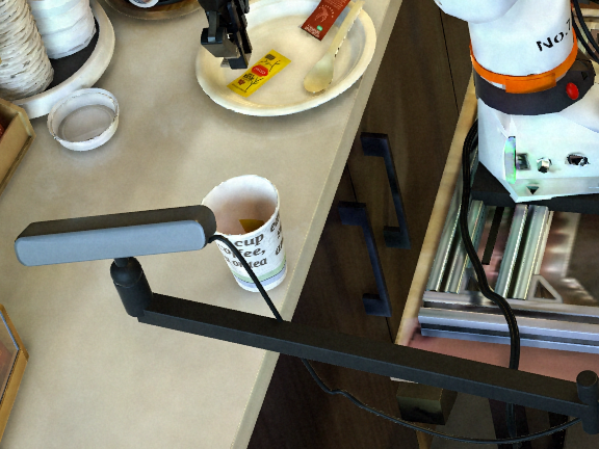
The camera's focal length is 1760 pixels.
Q: I'd like the distance from the camera to the round white holder at (89, 62).
(1) 1.1 m (2) 2.2 m (3) 1.6 m
A: (2)
Q: I'd like the distance from the camera to pixel (319, 399).
(1) 2.1 m (2) 1.0 m
A: (1)
Q: I'd like the distance from the camera to the small white lid at (98, 120).
(1) 0.5 m (2) 2.2 m (3) 1.3 m (4) 0.8 m
A: (2)
Q: I'd like the distance from the camera to pixel (505, 381).
(1) 0.7 m (2) 1.5 m
A: (2)
